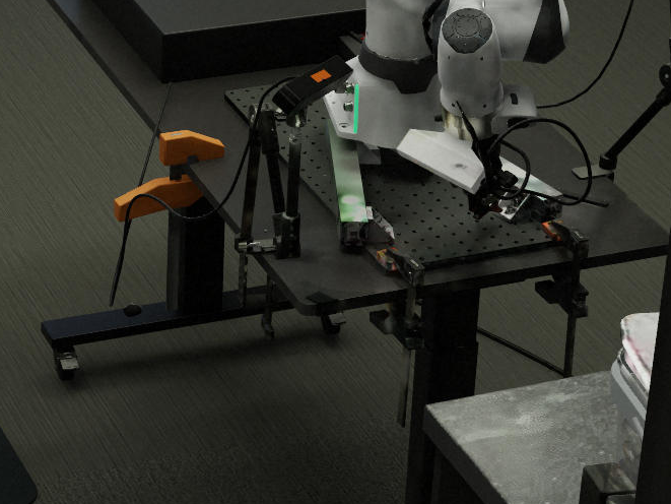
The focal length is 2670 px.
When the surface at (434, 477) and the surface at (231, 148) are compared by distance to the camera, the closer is the surface at (434, 477).
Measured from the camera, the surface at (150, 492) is 4.62m away.
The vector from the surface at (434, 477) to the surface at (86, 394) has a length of 1.67m.
